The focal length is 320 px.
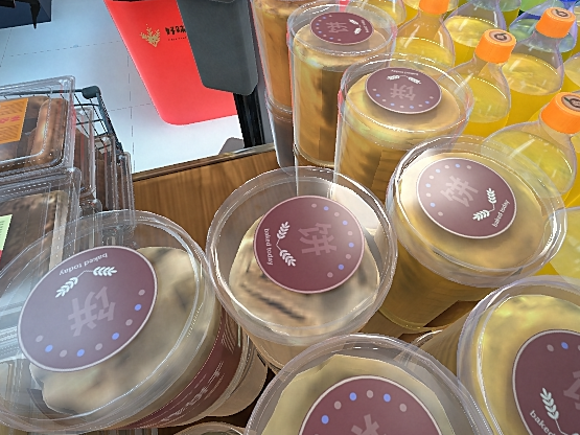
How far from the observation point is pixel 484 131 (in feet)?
1.016

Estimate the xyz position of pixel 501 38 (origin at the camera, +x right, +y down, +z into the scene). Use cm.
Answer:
(19.2, -16.3, 27.1)

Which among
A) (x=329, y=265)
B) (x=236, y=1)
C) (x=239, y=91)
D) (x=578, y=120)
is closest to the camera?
(x=329, y=265)

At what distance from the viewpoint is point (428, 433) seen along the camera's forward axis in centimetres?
13.7

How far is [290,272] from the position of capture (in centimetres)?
18.2

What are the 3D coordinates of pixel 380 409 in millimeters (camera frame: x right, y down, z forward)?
(42, 87, 144)

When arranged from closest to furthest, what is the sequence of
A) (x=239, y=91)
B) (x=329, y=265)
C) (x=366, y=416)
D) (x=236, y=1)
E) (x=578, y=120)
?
1. (x=366, y=416)
2. (x=329, y=265)
3. (x=578, y=120)
4. (x=236, y=1)
5. (x=239, y=91)

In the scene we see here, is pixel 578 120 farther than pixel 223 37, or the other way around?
pixel 223 37

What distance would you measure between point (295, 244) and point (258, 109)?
1134 millimetres

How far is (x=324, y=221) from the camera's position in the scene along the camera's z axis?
0.655ft

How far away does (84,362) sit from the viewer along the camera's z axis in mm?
164

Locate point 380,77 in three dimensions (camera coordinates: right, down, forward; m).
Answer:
(0.082, -0.125, 0.278)

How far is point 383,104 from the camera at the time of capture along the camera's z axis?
25.8 centimetres

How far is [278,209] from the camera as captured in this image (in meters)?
0.206

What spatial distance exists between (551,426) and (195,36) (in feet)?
3.447

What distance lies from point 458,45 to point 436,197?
298mm

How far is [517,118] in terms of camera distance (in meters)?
0.352

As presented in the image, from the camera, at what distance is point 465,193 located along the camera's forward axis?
0.205 metres

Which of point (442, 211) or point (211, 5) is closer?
point (442, 211)

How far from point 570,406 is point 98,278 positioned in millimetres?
246

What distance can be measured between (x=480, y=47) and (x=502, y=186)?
0.524 ft

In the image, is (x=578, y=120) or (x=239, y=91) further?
(x=239, y=91)

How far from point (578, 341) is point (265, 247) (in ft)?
0.570
